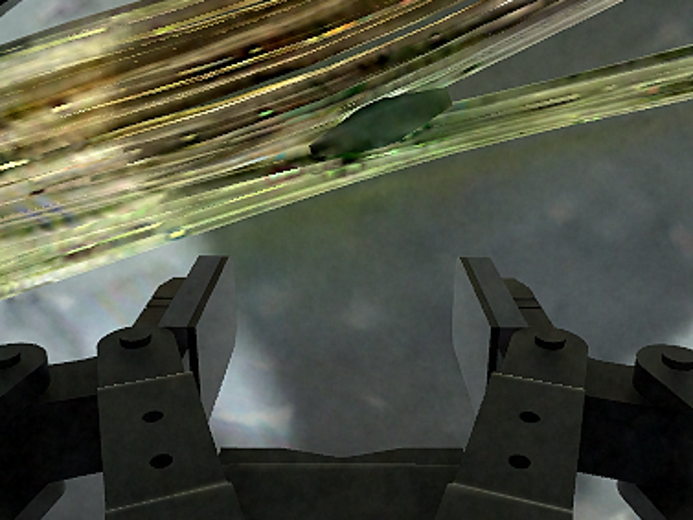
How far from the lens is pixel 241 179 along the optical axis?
0.780 ft

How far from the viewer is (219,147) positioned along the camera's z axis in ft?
0.751

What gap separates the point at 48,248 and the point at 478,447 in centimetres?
20.8

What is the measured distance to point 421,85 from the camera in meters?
0.220

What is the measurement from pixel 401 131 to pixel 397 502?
0.152 metres

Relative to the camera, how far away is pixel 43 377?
0.108 m

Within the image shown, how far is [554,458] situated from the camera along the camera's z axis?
0.258ft

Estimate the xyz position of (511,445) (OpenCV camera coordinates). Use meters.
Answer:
(0.019, 0.021, 0.081)

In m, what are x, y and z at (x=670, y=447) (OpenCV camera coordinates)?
(0.049, 0.028, 0.107)

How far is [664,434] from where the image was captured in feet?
0.351

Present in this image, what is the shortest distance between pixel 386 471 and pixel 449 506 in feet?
0.062

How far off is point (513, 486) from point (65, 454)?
7.1 centimetres

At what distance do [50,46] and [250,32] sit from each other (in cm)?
6.3

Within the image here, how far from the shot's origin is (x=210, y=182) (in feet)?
0.782

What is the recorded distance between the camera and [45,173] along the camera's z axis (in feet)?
0.759

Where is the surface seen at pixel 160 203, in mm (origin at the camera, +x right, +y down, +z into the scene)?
(-63, -20, 242)

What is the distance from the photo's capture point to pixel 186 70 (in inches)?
8.40

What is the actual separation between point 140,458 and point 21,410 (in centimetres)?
3.5
